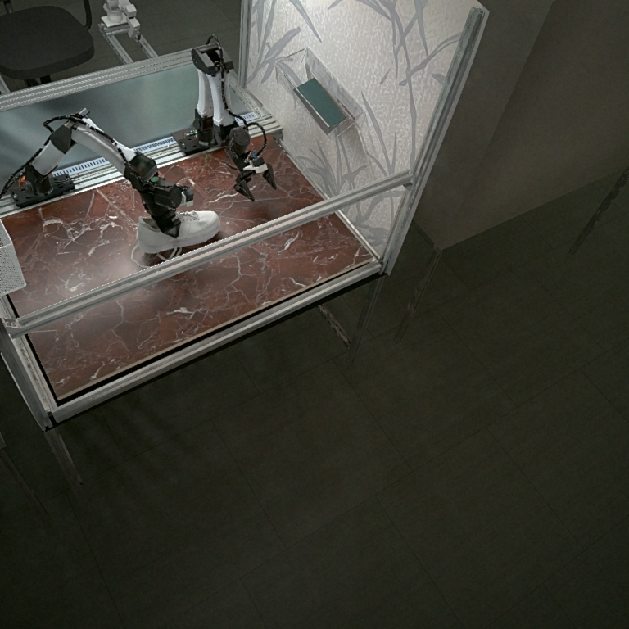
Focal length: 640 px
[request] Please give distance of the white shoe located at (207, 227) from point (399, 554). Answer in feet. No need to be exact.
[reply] 5 ft.
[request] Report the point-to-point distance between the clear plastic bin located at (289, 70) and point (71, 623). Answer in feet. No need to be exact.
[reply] 7 ft.
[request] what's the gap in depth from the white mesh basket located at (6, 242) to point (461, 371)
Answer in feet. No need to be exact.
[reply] 4 ft.
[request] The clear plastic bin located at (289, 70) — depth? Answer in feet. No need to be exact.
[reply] 7 ft.
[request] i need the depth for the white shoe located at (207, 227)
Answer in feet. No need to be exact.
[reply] 7 ft.
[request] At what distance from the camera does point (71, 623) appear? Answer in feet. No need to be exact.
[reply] 7 ft.
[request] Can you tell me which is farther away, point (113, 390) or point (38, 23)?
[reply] Point (38, 23).
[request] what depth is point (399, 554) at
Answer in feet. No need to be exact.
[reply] 8 ft.
